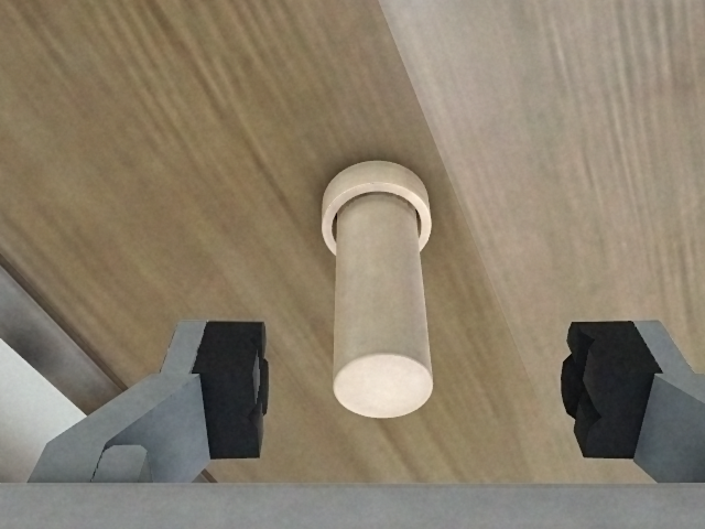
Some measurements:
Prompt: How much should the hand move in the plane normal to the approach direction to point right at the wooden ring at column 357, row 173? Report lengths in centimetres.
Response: left by 1.0 cm, down by 2.4 cm

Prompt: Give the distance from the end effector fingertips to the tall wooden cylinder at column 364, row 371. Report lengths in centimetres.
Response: 8.1 cm

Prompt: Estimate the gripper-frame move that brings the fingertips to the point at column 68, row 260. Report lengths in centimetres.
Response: left by 12.6 cm, down by 6.8 cm, forward by 15.4 cm

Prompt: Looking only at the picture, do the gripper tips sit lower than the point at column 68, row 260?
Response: yes

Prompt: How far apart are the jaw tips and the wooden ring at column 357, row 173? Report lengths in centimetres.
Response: 14.2 cm

